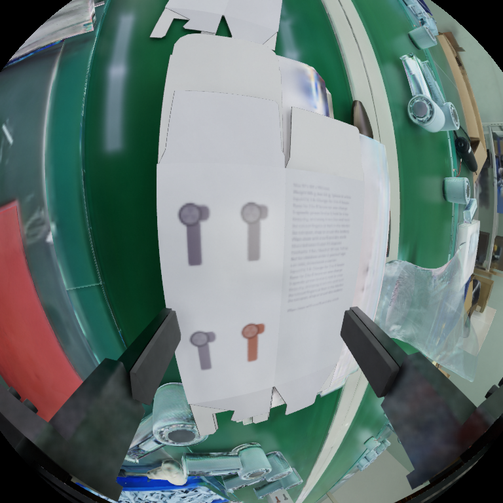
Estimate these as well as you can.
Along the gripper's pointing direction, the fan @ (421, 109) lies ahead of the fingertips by 7.0 inches.
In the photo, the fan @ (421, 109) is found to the right of the gripper.
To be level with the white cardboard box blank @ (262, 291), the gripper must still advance 1.2 inches.
